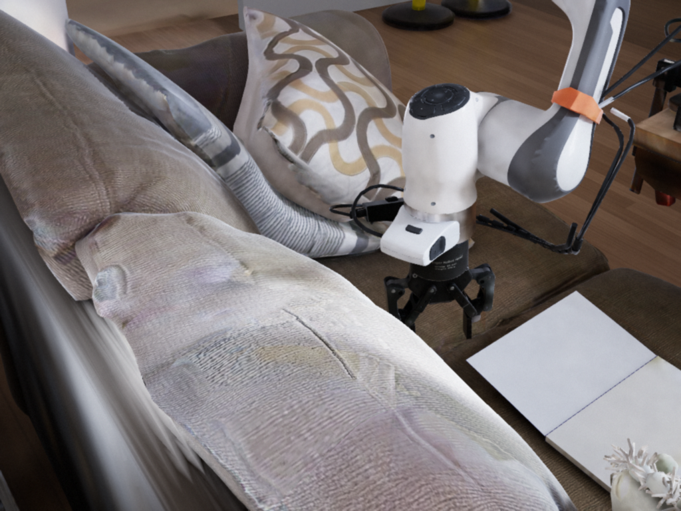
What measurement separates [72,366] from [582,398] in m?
0.668

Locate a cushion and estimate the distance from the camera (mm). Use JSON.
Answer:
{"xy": [293, 382], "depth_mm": 626}

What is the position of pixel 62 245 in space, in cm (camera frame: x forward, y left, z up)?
(84.0, 27.9, 1.0)

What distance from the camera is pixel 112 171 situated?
0.882 meters

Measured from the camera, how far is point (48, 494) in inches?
63.57

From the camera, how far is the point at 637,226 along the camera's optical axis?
2419mm

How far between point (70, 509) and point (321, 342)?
111.9cm

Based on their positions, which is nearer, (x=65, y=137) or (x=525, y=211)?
(x=65, y=137)

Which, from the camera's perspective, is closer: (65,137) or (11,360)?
(65,137)

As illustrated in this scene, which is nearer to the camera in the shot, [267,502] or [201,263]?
[267,502]

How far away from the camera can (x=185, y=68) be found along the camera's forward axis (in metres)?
1.543

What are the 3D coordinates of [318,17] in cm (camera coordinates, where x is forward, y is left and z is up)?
(167.6, 4.3, 47.7)

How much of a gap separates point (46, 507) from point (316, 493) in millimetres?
1215

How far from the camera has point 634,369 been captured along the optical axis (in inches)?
46.26

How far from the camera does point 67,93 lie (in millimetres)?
1051

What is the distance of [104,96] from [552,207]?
1.702m

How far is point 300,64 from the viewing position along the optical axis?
1345mm

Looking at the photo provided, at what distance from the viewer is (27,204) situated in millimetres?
858
